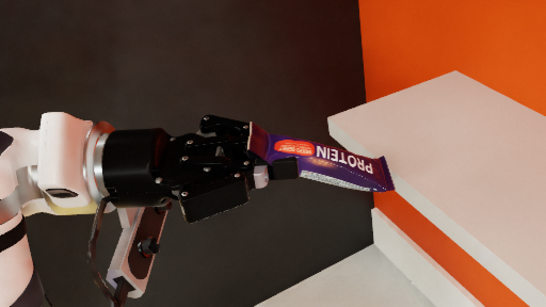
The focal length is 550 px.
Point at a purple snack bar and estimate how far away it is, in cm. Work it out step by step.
Location: (358, 175)
Edge pixels: (247, 141), (393, 179)
Apparent size = sqrt((393 - 247)^2 + (179 - 141)^2) = 151 px
Actual size: about 14.0 cm
Distance = focal length * actual size / apparent size = 550 * 14.0 / 151 = 51.0 cm
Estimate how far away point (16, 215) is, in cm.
46.0
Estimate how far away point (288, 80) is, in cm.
87.3
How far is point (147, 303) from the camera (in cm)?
96.1
